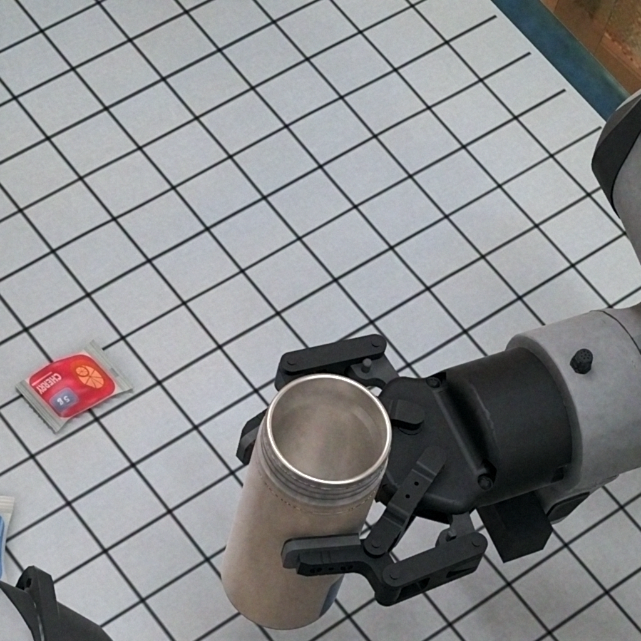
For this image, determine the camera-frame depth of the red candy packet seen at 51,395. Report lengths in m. 1.35 m.
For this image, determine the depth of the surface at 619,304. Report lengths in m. 1.46 m.
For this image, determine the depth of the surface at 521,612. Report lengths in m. 1.33 m.
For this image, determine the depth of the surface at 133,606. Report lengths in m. 1.29 m.
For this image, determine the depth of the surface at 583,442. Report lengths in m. 1.15 m.
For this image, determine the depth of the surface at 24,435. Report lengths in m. 1.34 m.
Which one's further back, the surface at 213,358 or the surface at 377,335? The surface at 213,358.
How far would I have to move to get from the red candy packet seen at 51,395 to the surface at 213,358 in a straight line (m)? 0.11 m.
